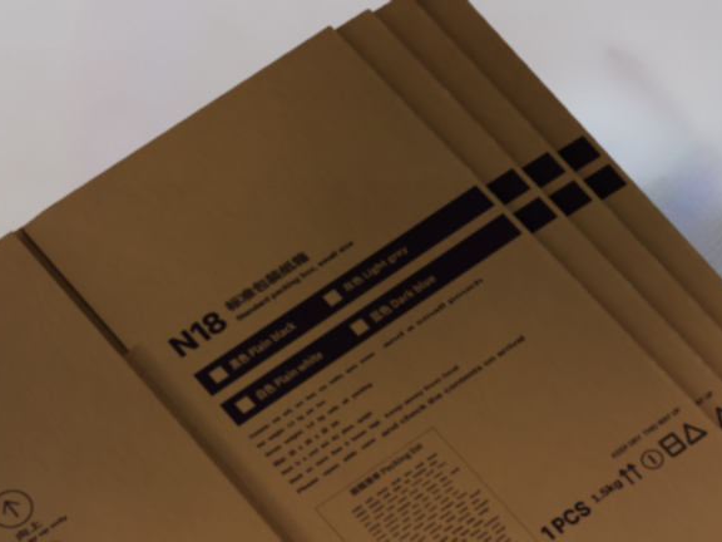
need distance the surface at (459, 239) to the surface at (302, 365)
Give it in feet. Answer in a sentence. The distance of the surface at (459, 239) from the surface at (302, 365) is about 0.4 feet.
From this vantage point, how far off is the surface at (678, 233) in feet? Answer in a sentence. Seen from the camera, the surface at (678, 233) lies at a depth of 6.4 feet.
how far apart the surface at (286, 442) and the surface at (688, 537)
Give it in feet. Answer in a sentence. Going straight from the surface at (286, 442) to the surface at (688, 537) covers 0.7 feet.
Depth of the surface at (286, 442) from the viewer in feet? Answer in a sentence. The scene depth at the surface at (286, 442) is 6.2 feet.
